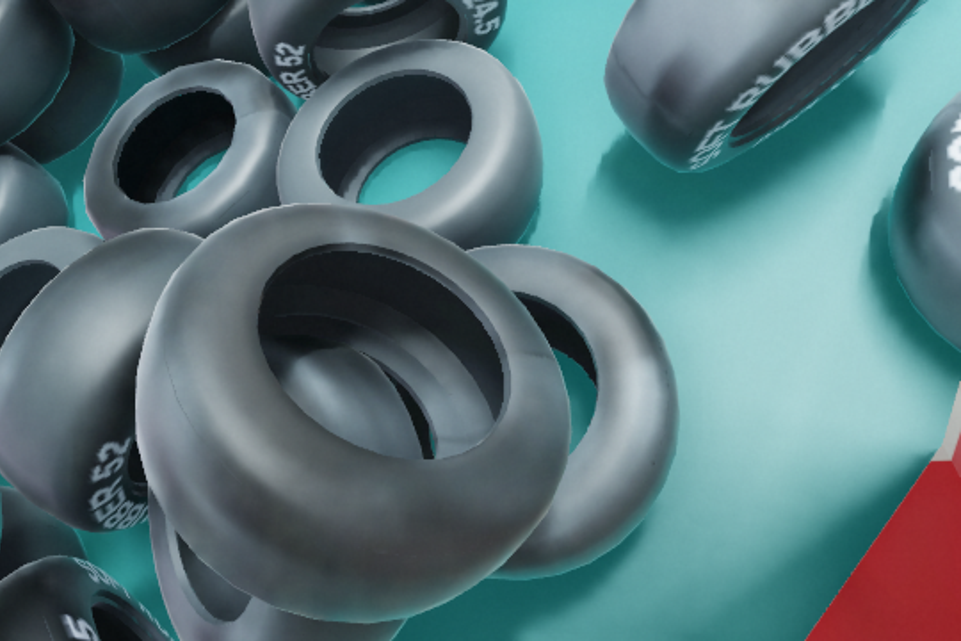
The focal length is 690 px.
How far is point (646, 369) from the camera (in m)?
0.091
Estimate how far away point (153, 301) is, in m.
0.094
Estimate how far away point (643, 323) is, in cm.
9.4
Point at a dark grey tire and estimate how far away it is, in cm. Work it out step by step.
Pixel: (210, 369)
Opposite edges: (179, 267), (507, 558)
Span in pixels = √((507 - 179)² + (558 - 267)²) = 438 px
Physical span ≈ 4.4 cm
Distance = focal length × physical span / span in pixels = 690 × 4.4 / 438 = 6.9 cm
